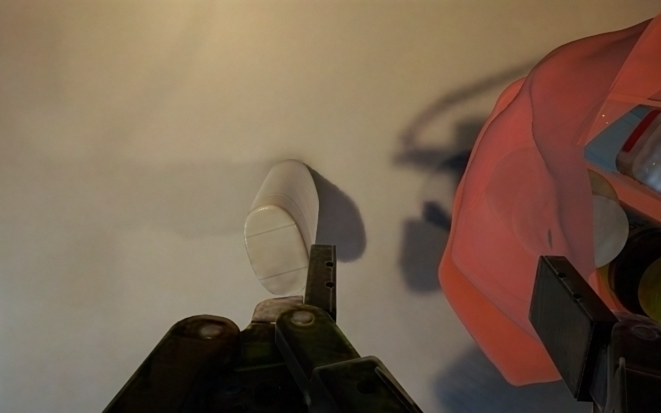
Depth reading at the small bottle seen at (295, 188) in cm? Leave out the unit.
30.4
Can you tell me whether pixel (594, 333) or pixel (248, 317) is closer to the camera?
pixel (594, 333)
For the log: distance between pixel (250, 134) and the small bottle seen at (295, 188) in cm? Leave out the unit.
8.4
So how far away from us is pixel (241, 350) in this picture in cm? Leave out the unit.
11.8
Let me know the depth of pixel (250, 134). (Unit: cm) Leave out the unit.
37.1
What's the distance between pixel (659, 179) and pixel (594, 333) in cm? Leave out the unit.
18.2
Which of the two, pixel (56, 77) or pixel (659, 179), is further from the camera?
pixel (56, 77)
